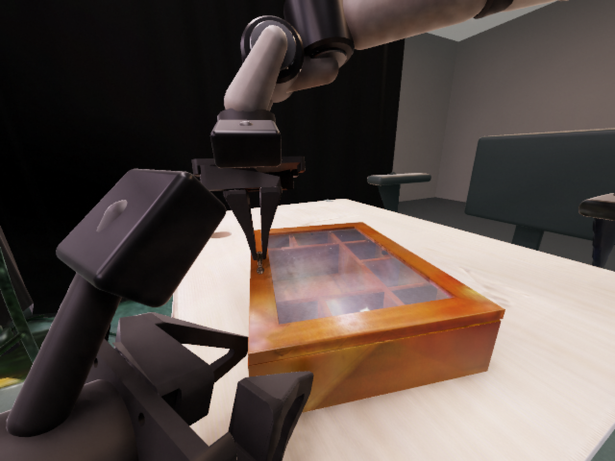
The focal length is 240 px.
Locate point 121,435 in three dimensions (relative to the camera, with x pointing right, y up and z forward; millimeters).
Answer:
(-59, -65, 76)

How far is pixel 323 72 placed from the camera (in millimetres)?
243

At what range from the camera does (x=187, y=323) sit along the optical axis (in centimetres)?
15.1

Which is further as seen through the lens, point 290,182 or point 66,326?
point 290,182

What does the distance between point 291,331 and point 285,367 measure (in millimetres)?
22

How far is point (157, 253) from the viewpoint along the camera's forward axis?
0.236ft

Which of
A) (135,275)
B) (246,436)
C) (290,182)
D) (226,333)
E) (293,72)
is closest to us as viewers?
(135,275)

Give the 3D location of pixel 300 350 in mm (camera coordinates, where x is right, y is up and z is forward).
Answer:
(-5, -77, 154)

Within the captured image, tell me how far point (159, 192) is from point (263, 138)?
8.6 centimetres

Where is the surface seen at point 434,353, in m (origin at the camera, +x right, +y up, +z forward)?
(0.096, -0.093, 0.182)

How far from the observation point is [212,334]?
0.158 metres

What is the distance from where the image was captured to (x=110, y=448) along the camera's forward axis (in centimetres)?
7.3

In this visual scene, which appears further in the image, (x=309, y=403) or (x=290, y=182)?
(x=290, y=182)

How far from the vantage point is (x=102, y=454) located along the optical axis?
7.1 cm

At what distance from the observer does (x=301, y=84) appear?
245 mm

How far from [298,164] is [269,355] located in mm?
168

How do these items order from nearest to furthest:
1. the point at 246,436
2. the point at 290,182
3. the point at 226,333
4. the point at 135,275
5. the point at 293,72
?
the point at 135,275
the point at 246,436
the point at 226,333
the point at 293,72
the point at 290,182

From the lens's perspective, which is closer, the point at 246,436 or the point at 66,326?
the point at 66,326

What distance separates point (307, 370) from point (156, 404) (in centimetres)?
10.2

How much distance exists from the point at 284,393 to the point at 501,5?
13.64 inches

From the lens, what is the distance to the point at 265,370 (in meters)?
0.154

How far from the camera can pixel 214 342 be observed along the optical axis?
160mm

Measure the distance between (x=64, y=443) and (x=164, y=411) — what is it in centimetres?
2.5
